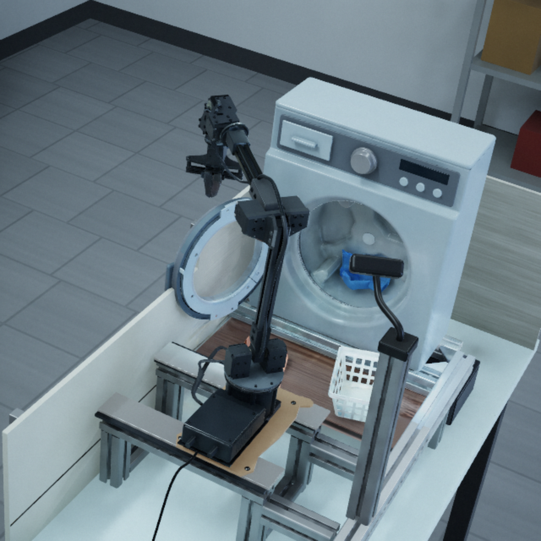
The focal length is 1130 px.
Q1. Determine whether the washing machine dial at (359, 158) is positioned farther from the camera than the spot at pixel (395, 261). (Y/N)
A1. Y.

Q2. what is distance of the washing machine soap drawer at (304, 142) to the camera
A2. 2.02 m.

Q3. Which of the two, the spot at pixel (394, 453) or the spot at pixel (231, 334), is further from the camera?
A3. The spot at pixel (231, 334).

